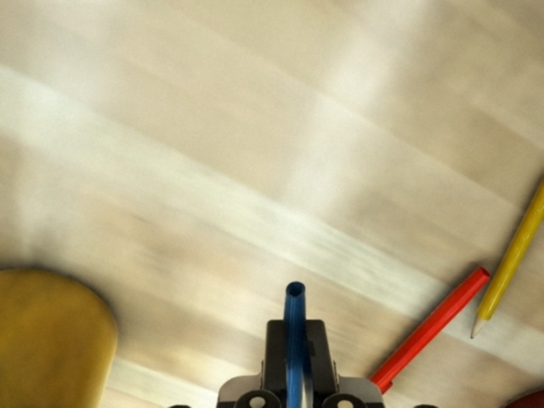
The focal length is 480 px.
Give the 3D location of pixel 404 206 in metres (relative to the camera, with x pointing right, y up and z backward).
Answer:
(0.061, -0.001, -0.221)

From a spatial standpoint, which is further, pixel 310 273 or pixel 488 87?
pixel 310 273

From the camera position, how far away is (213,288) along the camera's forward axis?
0.805 ft

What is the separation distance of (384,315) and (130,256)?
134 mm

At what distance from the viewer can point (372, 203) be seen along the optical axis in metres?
0.22

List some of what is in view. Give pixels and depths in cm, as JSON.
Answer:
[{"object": "yellow pencil", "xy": [515, 248], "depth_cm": 22.6}, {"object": "red pen", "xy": [479, 275], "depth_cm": 23.1}]

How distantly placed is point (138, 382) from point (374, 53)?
0.22m

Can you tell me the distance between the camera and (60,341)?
0.686 ft

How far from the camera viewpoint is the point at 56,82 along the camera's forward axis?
191 millimetres

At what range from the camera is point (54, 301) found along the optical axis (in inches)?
8.76

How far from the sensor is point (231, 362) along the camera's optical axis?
273 millimetres

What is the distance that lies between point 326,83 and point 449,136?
0.06 metres

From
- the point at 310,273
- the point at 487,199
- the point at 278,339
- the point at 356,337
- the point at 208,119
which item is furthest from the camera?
the point at 356,337

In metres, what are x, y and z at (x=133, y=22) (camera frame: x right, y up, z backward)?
(-0.052, 0.068, -0.180)

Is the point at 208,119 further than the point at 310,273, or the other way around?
the point at 310,273

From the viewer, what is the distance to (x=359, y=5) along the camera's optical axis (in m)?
0.18

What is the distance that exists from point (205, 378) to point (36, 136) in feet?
0.53

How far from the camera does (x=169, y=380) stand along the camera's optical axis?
0.919 ft
